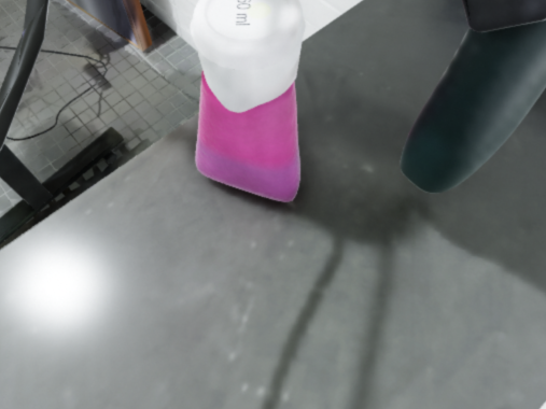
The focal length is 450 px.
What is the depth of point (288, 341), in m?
0.198
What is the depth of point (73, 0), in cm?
164.2
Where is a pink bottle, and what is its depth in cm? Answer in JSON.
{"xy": [233, 28], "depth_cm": 15.0}
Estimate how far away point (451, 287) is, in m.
0.203
